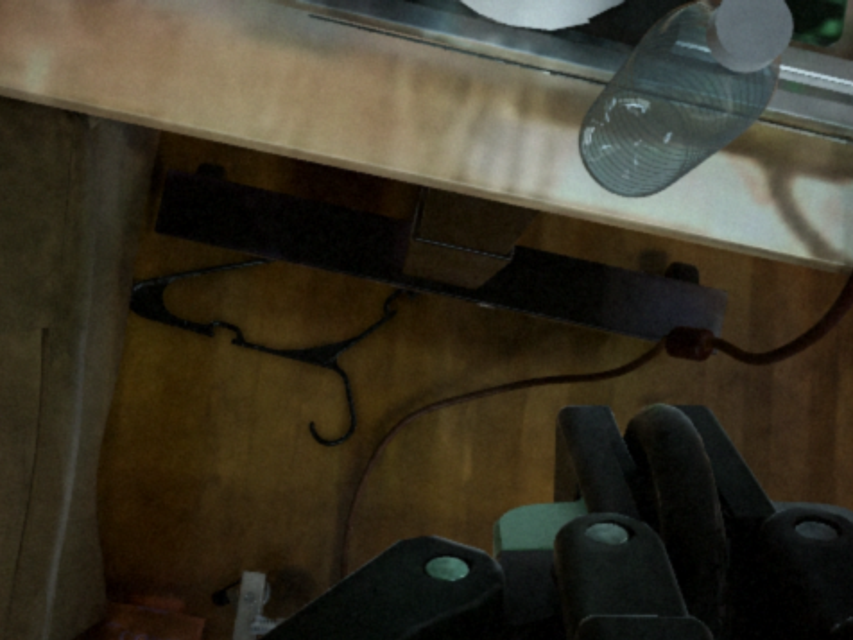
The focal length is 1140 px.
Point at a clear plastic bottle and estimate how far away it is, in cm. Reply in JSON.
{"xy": [680, 77], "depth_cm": 45.9}
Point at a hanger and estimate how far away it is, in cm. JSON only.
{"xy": [153, 311], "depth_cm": 133.3}
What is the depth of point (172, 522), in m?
1.321
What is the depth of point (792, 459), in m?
1.356
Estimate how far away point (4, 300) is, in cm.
89.8
